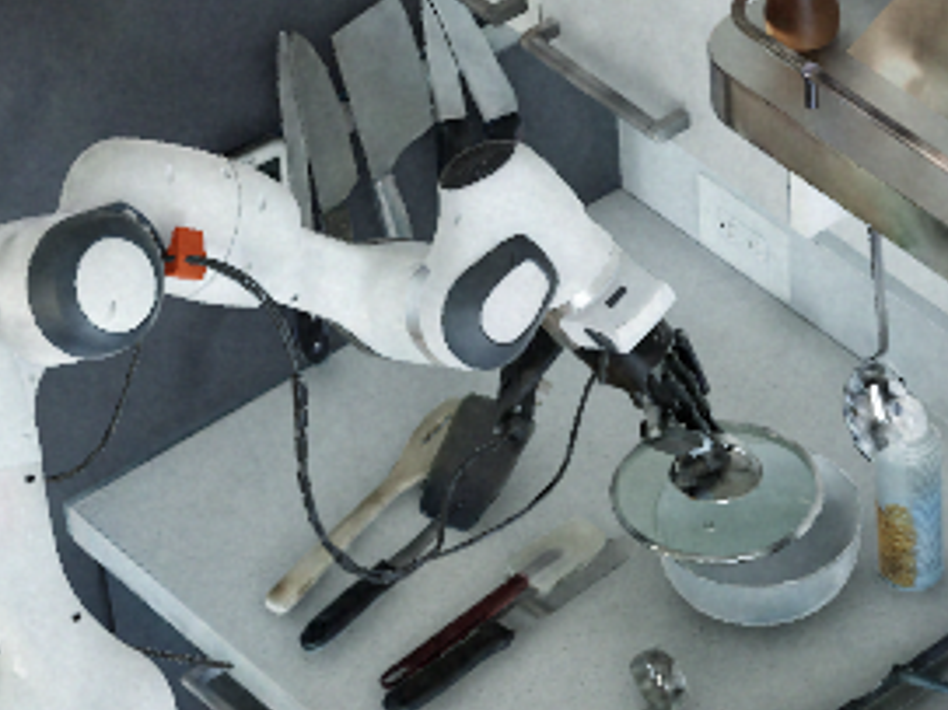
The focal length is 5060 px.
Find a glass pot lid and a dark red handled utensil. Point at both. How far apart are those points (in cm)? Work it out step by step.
Glass pot lid: at (673, 512), depth ≈ 415.2 cm
Dark red handled utensil: at (547, 550), depth ≈ 433.2 cm
Gap in the image plane ≈ 12.1 cm
Depth gap = 433.2 - 415.2 = 18.0 cm
Distance = √(gap in the image plane² + depth gap²) = √(12.1² + 18.0²) = 21.7 cm
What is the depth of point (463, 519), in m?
4.364
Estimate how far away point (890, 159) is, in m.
3.464
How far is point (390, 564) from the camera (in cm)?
431.6
